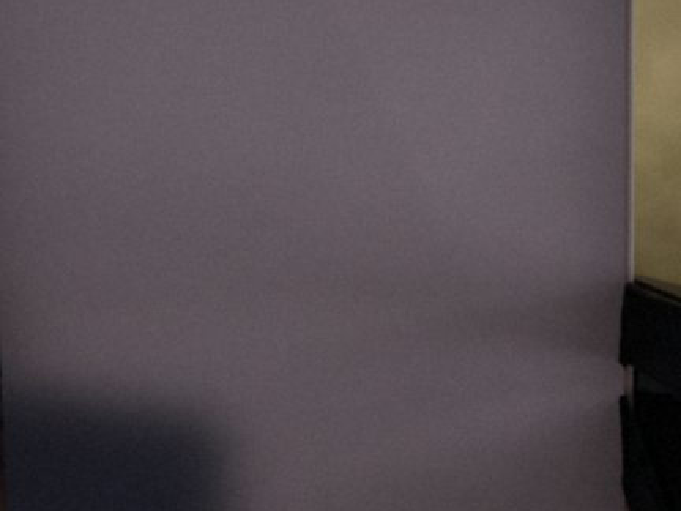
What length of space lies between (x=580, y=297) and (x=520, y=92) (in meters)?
0.024

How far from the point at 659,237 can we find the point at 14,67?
148 mm

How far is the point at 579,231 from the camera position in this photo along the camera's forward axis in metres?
0.100

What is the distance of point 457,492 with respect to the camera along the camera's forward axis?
105 mm

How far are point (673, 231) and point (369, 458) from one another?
0.120 meters

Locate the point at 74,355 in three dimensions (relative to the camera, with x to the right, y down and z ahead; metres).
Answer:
(-0.030, 0.011, 0.102)

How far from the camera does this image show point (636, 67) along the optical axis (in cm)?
18.5

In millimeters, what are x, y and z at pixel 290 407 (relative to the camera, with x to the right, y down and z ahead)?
(-6, 17, 103)

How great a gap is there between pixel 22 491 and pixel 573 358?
0.065m

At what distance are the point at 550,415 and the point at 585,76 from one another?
0.039 meters

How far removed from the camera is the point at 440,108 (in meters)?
0.097

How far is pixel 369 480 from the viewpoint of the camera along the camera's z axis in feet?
0.344

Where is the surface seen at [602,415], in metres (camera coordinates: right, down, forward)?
(0.030, 0.018, 0.104)

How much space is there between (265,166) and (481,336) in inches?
1.23

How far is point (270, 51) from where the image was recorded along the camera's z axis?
0.096 m

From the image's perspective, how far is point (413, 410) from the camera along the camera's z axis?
0.103m

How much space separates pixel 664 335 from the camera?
0.291 feet

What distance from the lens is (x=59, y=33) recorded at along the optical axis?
9.5cm
